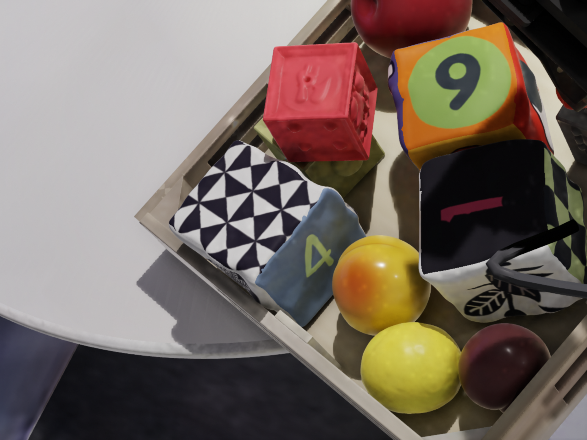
Can you tell if the yellow fruit at [406, 369] is closer to the camera than point [372, 71]? Return a boolean.
true

Can you tell if point [113, 377] is closer to the camera than point [69, 315]? Return a boolean.
false

Can you tell if point [384, 62] is closer to the camera than point [476, 221]? Return a boolean.
false

Can you tell if point [107, 201] is closer to the camera than the patterned cube at [259, 209]? Return a boolean.
false

Work out how far point [372, 71] is from the yellow fruit at [406, 369]. I need it in millimetres.
approximately 254 mm

